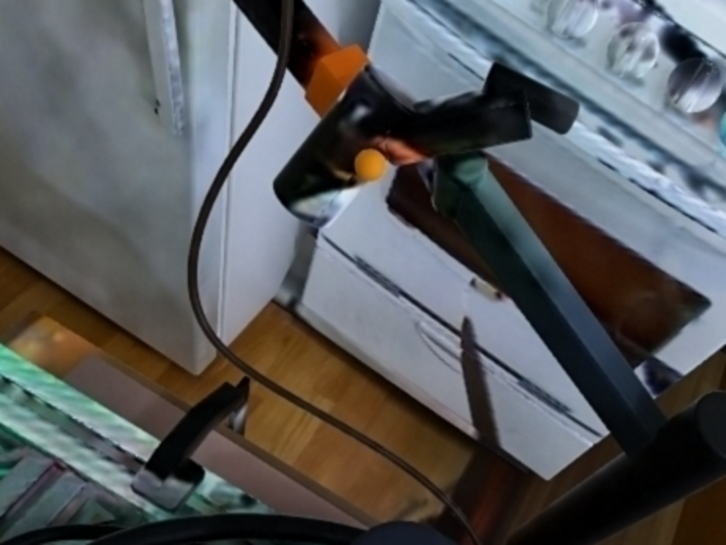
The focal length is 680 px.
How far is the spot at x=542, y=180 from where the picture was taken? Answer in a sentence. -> In camera coordinates, the spot at x=542, y=180 has a depth of 84.7 centimetres.
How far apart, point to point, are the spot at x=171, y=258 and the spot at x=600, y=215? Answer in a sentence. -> In the real scene, the spot at x=171, y=258 and the spot at x=600, y=215 are separated by 58.8 centimetres, point to point.
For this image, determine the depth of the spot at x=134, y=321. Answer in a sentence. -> Seen from the camera, the spot at x=134, y=321 lies at a depth of 123.4 centimetres.
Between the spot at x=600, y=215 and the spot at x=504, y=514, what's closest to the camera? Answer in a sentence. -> Looking at the spot at x=600, y=215 and the spot at x=504, y=514, what sits nearer the lens is the spot at x=600, y=215.
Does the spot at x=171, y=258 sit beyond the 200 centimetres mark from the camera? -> No
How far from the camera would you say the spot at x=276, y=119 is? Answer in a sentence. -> The spot at x=276, y=119 sits 92.8 centimetres from the camera.
